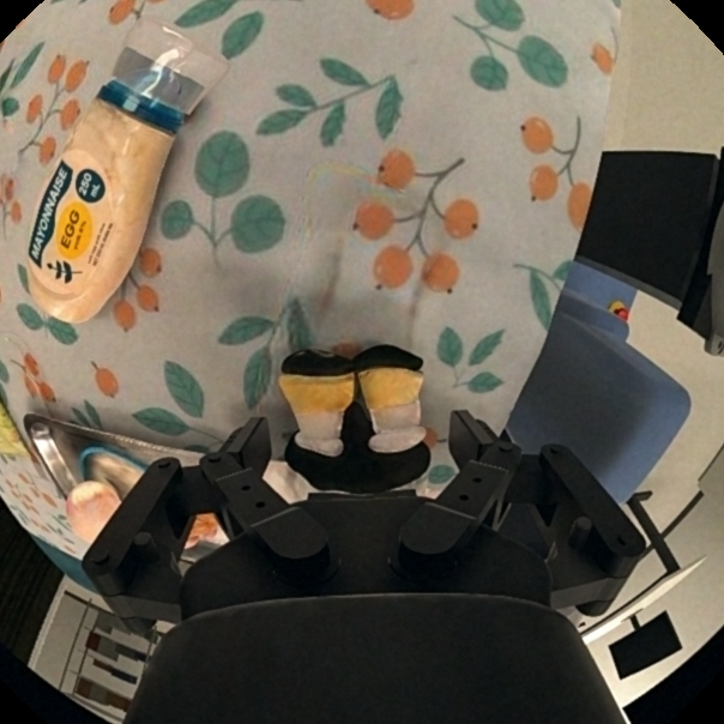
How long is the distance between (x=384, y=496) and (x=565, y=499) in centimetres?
5.4

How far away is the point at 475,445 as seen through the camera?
0.115m

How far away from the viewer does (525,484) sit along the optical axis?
9.9 centimetres

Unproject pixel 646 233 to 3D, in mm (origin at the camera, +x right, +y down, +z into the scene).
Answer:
(269, -121, 211)

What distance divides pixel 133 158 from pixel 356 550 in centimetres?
16.5

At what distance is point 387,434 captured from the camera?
0.503 ft

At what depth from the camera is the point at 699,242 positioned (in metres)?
0.154

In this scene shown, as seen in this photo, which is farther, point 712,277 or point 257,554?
point 712,277

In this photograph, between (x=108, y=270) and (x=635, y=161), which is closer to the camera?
(x=108, y=270)

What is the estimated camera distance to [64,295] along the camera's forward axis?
11.8 cm

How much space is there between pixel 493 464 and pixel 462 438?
0.035m

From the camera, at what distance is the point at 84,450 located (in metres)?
0.225

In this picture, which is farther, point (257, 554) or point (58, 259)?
point (58, 259)

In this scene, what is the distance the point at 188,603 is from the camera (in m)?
0.047

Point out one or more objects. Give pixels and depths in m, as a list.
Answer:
- mayonnaise bottle (80, 203): 0.098 m
- silver metal tray (48, 445): 0.216 m

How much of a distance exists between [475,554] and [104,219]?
184 millimetres

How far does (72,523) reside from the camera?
192 millimetres

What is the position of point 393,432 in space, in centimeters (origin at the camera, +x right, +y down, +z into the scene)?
(1.5, 3.4, 15.5)
